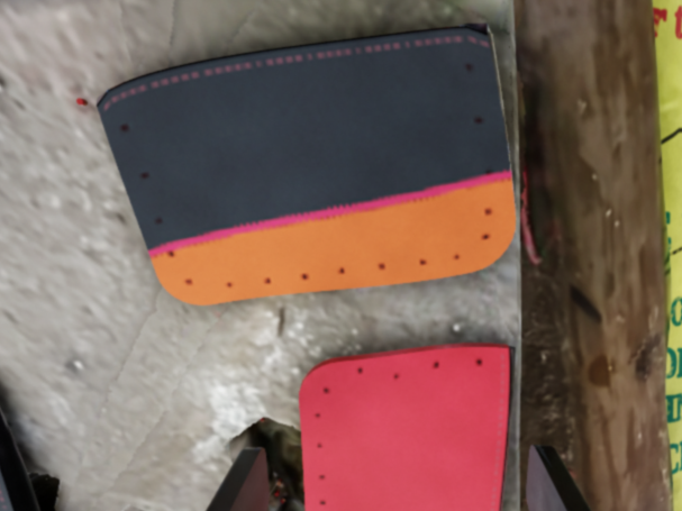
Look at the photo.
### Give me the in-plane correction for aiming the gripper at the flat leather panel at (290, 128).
1.2 inches left and 4.0 inches up

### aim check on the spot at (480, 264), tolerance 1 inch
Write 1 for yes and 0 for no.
0

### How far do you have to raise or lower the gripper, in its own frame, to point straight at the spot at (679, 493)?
2.8 inches down

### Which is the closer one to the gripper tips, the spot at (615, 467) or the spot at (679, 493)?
the spot at (615, 467)

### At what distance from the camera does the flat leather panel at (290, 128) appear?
4.4 inches

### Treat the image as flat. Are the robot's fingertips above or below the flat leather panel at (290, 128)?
below

